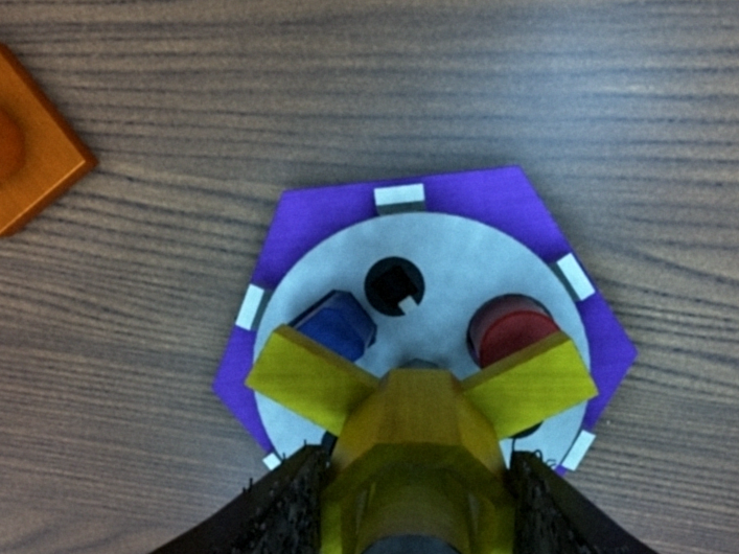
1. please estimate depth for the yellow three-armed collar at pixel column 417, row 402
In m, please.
0.09
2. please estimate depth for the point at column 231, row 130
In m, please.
0.18
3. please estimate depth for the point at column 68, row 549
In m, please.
0.22
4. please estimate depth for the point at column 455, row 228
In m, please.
0.14
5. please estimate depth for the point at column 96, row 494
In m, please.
0.21
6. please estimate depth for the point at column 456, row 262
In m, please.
0.14
